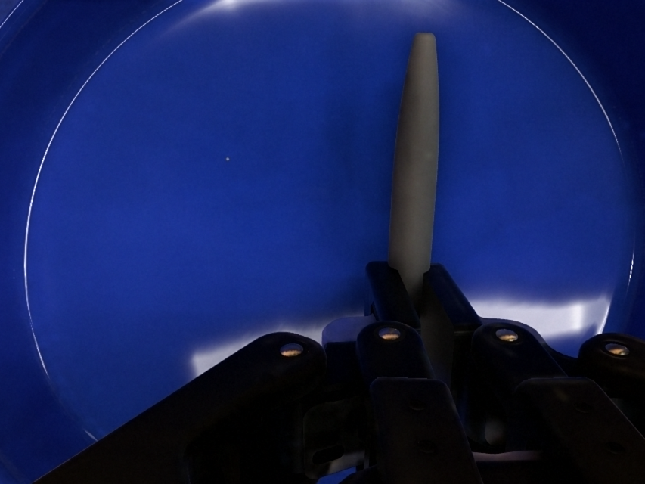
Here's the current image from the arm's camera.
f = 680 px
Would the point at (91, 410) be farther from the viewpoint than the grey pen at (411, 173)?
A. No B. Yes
B

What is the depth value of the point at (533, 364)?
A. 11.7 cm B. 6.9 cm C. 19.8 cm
A

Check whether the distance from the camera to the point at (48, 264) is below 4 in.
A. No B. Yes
A

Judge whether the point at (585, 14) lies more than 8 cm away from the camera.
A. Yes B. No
A

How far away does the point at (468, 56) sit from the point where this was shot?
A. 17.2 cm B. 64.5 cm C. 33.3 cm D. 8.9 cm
A

